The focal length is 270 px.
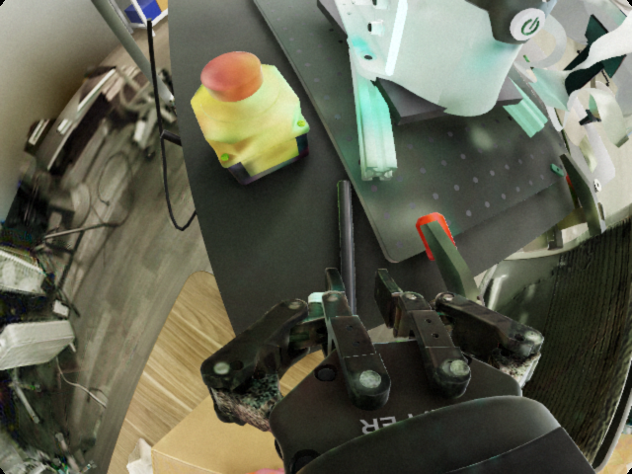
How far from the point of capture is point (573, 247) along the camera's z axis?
0.429m

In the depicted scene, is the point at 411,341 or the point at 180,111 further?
the point at 180,111

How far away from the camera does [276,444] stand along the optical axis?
65 millimetres

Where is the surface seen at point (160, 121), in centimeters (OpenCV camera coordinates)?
(-43.6, -32.3, 62.1)

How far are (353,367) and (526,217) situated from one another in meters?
0.275

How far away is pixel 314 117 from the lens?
0.250m

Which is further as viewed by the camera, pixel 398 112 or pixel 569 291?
pixel 569 291

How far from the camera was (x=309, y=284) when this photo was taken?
0.724 ft

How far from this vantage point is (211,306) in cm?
47.8

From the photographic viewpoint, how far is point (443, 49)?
0.494 feet

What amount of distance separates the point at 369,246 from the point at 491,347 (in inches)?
5.64

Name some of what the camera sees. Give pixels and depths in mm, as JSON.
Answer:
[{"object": "stop button", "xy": [227, 104], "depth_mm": 172}]

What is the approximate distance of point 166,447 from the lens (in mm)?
203

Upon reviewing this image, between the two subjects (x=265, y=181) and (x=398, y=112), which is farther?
(x=265, y=181)

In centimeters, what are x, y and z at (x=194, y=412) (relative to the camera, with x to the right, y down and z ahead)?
(-17.7, 25.4, 30.5)

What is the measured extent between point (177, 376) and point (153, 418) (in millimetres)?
143

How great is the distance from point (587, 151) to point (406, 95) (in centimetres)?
33.8

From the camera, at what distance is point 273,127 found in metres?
0.173
